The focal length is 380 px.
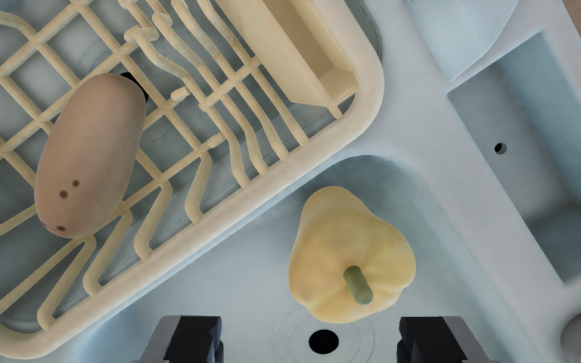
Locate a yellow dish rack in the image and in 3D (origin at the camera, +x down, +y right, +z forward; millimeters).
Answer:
[324, 75], at (-44, 14, 159)

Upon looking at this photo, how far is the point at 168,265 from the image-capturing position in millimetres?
139

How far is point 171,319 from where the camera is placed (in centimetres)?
9.5

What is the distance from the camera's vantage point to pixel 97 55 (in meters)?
0.175

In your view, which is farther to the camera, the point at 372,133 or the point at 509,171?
the point at 509,171

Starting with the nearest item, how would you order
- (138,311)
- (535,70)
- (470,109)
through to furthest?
(535,70) → (470,109) → (138,311)

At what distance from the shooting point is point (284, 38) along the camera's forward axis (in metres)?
0.118

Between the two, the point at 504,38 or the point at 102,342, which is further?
the point at 102,342

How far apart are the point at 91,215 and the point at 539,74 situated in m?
0.186

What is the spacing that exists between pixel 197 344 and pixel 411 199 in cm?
12.4

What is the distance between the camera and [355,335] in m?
0.227

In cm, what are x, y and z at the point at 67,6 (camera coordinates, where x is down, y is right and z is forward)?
(-7.4, -9.4, 16.2)

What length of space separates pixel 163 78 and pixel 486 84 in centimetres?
14.4

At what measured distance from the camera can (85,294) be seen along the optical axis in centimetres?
15.1

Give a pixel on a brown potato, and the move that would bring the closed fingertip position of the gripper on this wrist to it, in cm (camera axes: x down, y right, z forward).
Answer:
(90, 139), offset (-5.7, -8.4, 4.7)

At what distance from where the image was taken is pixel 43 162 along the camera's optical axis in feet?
0.504

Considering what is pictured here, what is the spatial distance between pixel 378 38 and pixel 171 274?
11.6cm

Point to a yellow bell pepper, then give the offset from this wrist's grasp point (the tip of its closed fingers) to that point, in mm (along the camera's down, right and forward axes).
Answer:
(349,263), offset (-9, 17, 45)

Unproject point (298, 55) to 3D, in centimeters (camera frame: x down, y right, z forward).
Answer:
(-3.9, 0.2, 12.0)

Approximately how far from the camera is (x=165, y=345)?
0.283 ft
